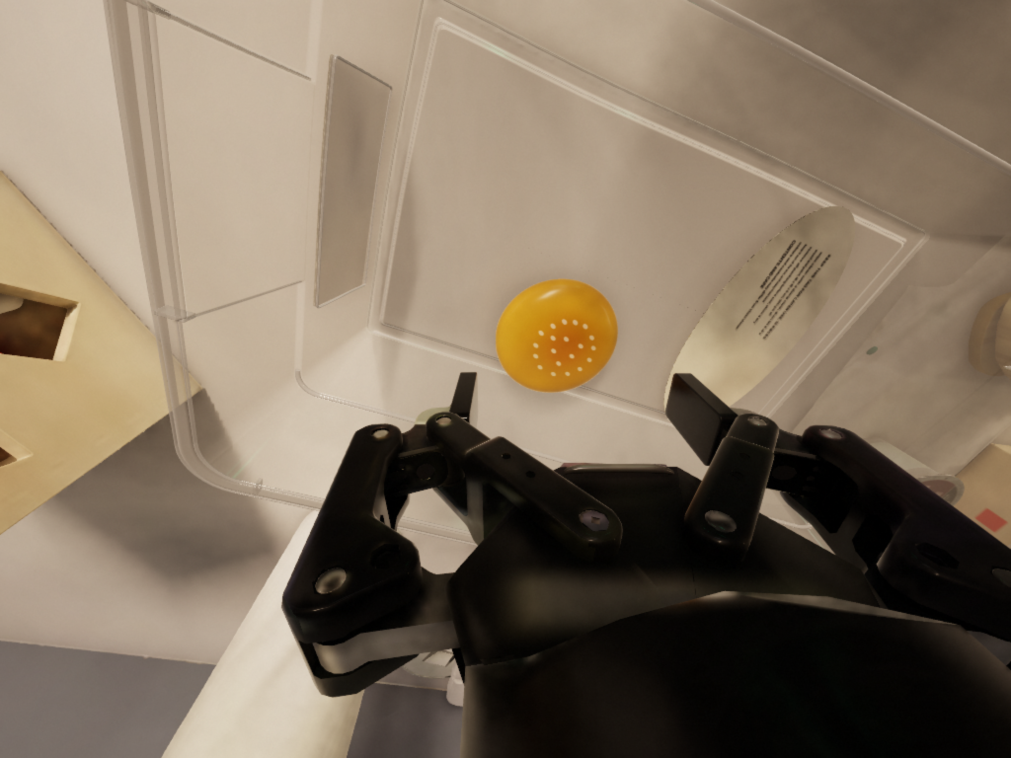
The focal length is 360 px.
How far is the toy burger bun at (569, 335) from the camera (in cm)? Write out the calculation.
Physical size ~ 7.1 cm
Edges: (495, 335), (617, 335)
Size in pixels = 617 - 495 = 122 px
Distance from the camera = focal length * physical size / size in pixels = 360 * 7.1 / 122 = 21.0 cm
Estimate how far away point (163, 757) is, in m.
0.179
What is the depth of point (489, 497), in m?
0.096
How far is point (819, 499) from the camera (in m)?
0.112
